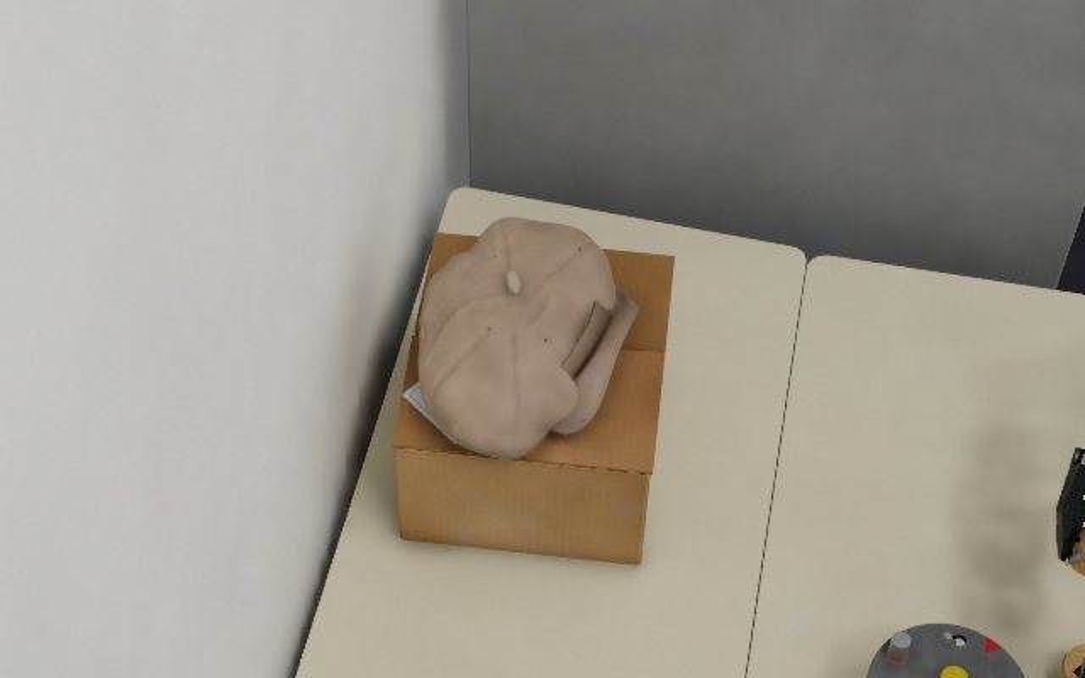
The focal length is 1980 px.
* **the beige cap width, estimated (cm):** 18
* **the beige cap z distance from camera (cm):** 168
